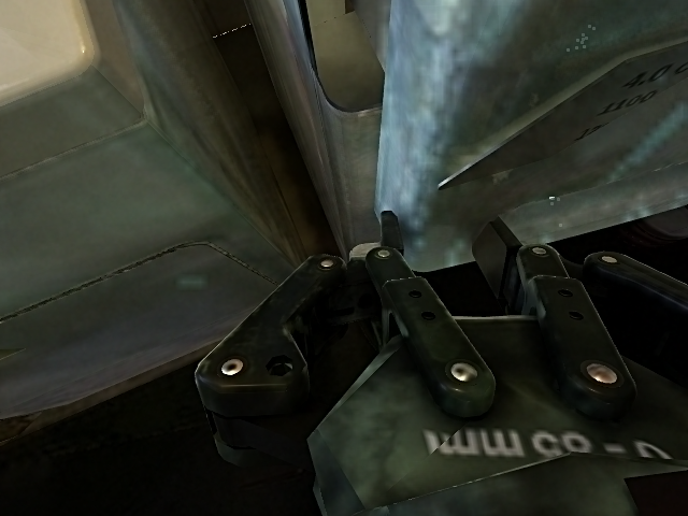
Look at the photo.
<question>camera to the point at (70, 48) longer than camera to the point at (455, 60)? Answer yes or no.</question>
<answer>Yes</answer>
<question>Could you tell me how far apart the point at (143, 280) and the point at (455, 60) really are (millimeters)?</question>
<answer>~387 millimeters</answer>
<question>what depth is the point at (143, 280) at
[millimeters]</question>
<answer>~378 millimeters</answer>
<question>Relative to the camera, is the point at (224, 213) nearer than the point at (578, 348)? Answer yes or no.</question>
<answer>No</answer>
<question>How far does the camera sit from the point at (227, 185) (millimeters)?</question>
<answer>~324 millimeters</answer>
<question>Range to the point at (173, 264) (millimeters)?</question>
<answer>~373 millimeters</answer>
